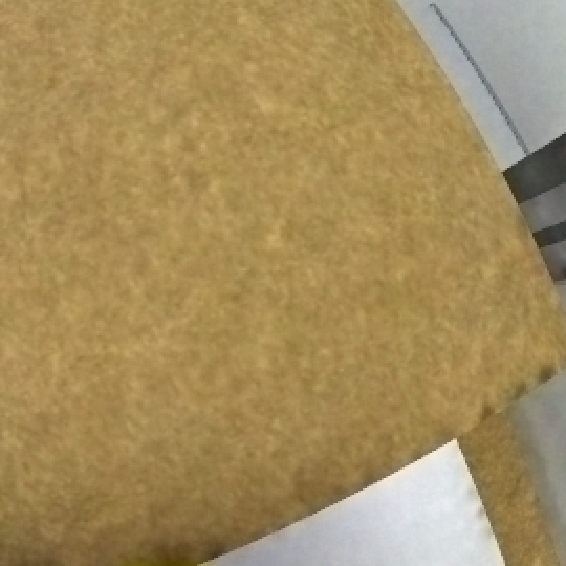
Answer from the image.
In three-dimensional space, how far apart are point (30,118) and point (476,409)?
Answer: Just about 0.260 m.
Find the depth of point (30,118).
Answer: About 0.241 m from the camera.
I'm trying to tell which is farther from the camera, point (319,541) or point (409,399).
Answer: Point (319,541), it's more distant.
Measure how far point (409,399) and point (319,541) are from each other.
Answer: Straight line: 0.160 m.
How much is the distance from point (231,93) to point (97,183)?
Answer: Approximately 0.077 m.
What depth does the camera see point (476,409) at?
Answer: That's 0.261 m.
